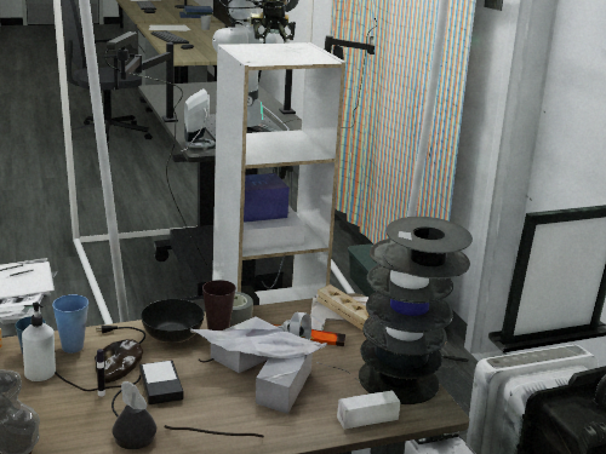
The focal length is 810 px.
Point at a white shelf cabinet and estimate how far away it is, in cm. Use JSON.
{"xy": [272, 148], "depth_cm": 253.0}
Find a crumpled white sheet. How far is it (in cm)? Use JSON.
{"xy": [287, 345], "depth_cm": 199.7}
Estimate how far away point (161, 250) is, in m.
4.097
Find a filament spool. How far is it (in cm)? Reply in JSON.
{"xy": [381, 280], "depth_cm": 194.1}
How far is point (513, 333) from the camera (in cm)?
185.2
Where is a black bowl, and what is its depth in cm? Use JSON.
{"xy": [184, 317], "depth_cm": 224.0}
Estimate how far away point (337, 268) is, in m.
4.117
